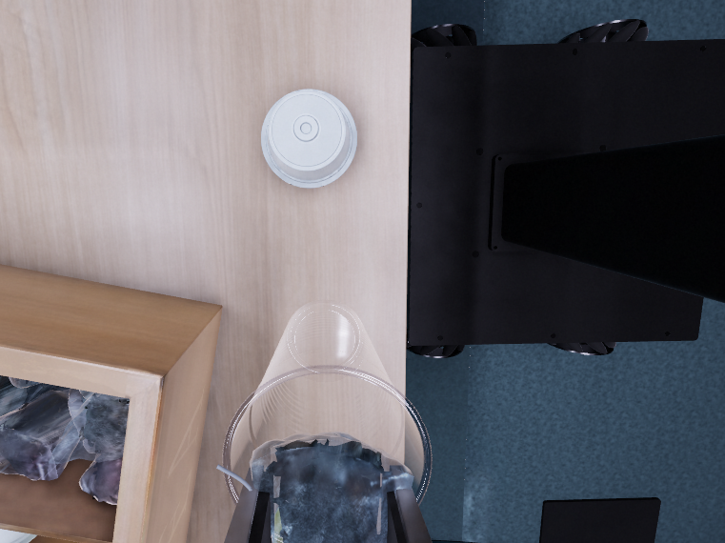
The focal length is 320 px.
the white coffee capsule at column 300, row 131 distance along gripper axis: 6.8 cm
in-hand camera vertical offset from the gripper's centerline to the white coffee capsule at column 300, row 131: up 11.9 cm
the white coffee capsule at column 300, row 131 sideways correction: left 1.1 cm
